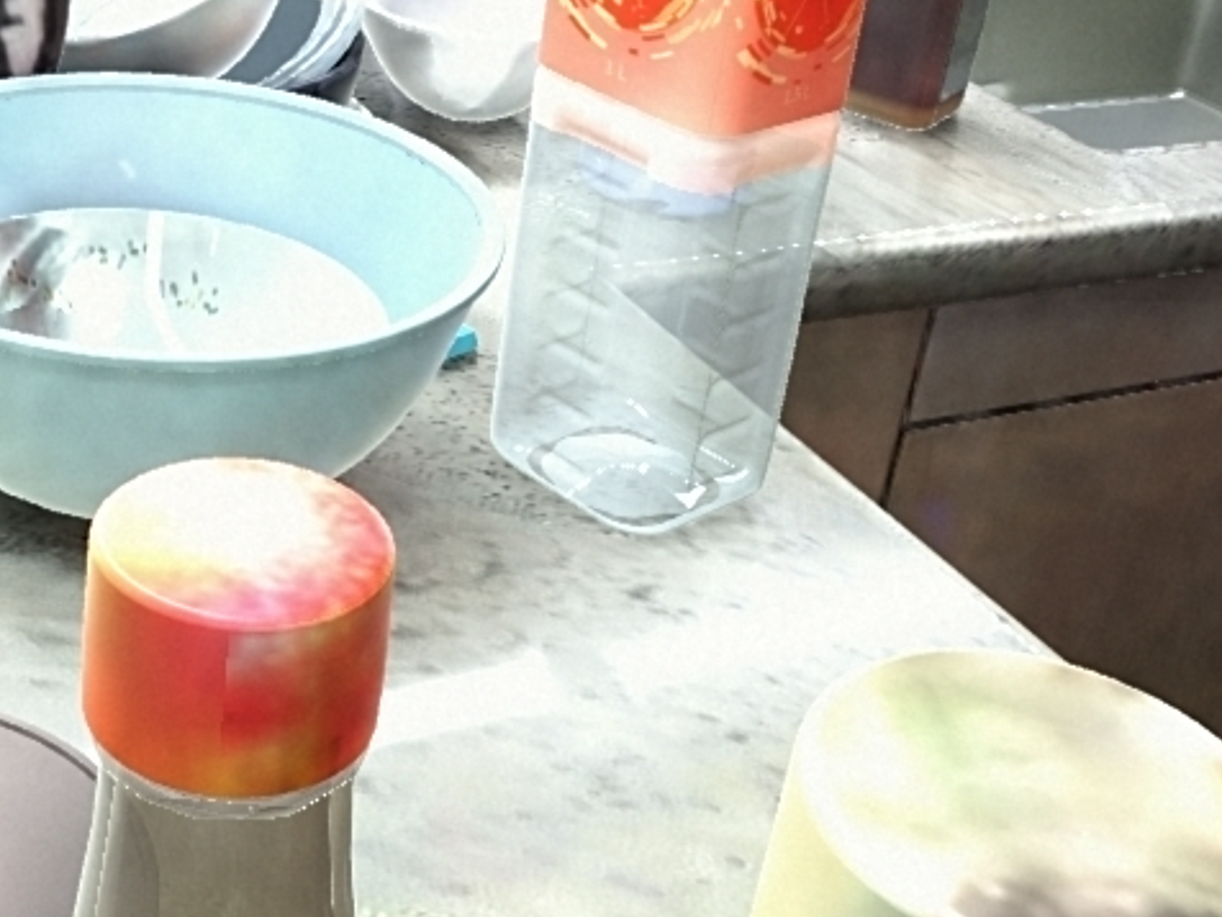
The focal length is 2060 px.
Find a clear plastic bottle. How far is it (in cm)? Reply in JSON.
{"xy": [635, 178], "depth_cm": 63.9}
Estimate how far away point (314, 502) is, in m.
0.211
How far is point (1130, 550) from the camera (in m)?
1.148
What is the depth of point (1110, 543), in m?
1.136
